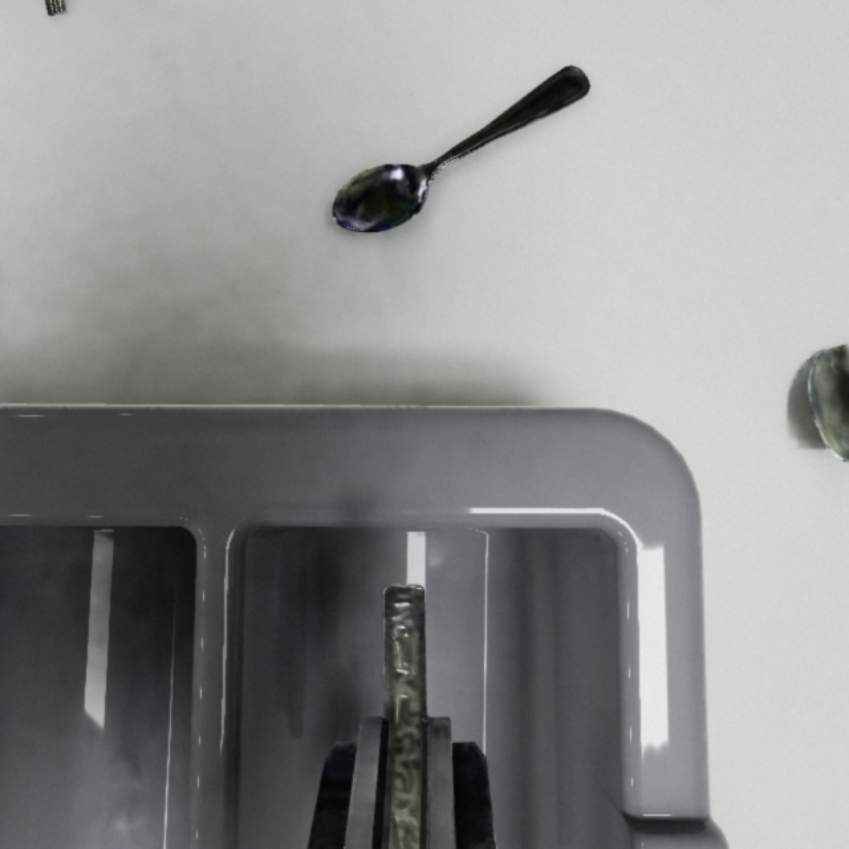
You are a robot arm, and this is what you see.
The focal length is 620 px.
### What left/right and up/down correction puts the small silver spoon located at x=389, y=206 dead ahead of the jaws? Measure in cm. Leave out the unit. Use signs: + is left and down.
[1.2, -13.4]

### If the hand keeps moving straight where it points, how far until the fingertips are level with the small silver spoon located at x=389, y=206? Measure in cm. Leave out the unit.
18.6

